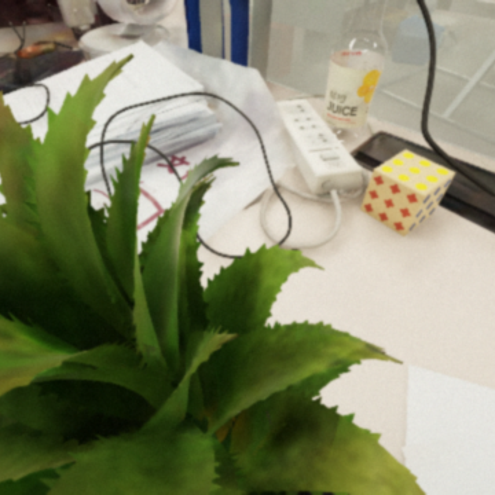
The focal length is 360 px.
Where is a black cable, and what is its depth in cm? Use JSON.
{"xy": [429, 140], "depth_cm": 39.3}
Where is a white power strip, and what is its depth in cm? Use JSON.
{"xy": [311, 139], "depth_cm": 43.6}
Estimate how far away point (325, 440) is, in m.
0.064
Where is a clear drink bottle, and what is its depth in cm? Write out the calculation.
Pixel: (347, 121)
Edge pixels: (330, 62), (379, 76)
Size in the image = sqrt((379 - 330)^2 + (76 - 62)^2) = 51 px
Real size: about 6.2 cm
Depth = focal length * real size / size in the image = 360 * 6.2 / 51 = 43.8 cm
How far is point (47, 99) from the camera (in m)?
0.445
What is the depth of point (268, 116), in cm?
45.7
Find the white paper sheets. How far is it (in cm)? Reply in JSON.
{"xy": [477, 404], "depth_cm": 26.3}
